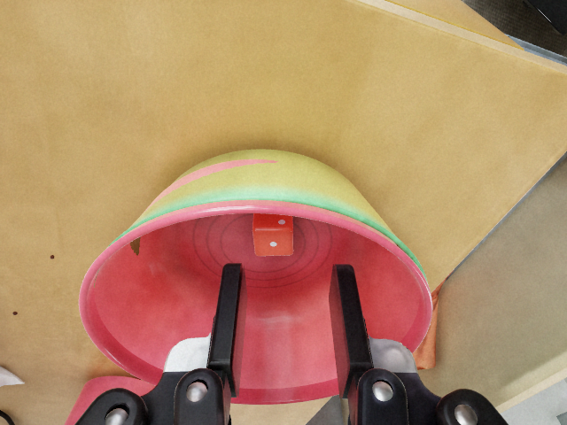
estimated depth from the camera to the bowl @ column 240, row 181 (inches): 4.1
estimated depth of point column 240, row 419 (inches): 12.6
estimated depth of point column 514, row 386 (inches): 16.3
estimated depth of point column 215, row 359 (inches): 3.8
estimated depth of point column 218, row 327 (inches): 4.1
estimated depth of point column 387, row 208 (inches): 6.1
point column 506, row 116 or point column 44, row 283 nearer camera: point column 506, row 116
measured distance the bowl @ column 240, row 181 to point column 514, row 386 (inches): 18.3
